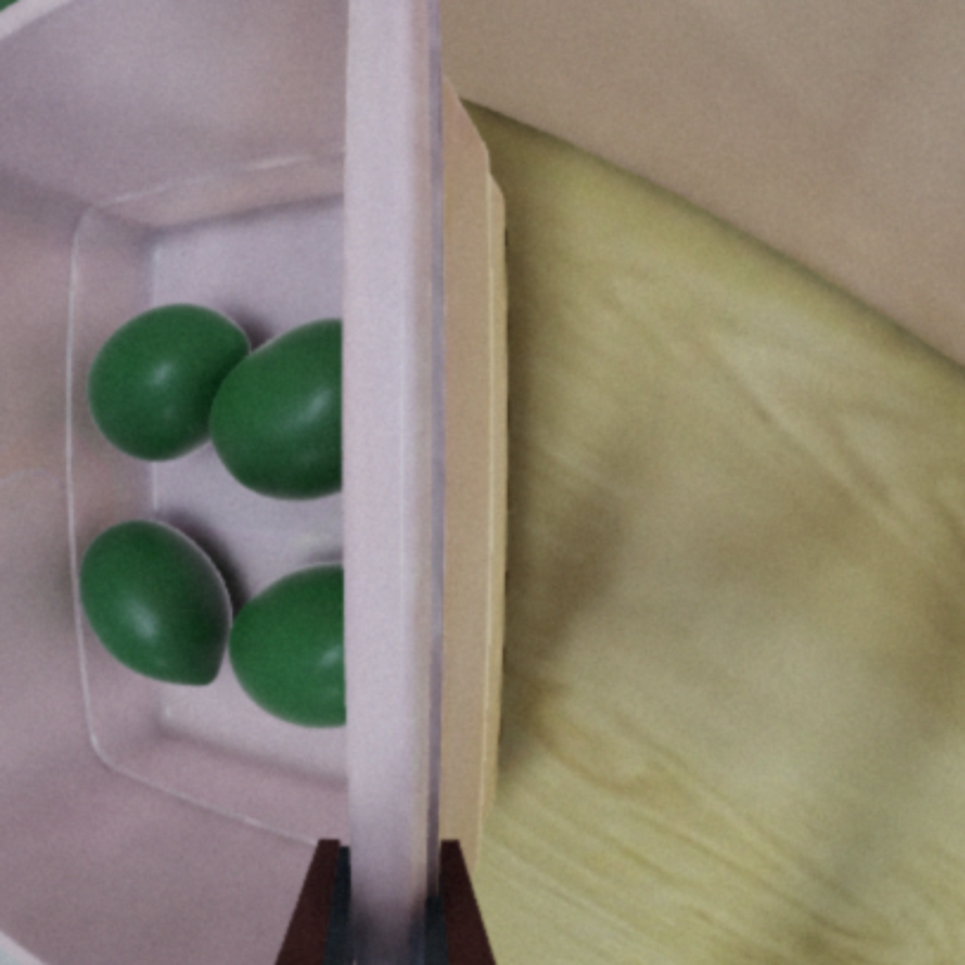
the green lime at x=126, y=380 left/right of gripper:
left
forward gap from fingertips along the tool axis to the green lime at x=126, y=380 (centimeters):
11
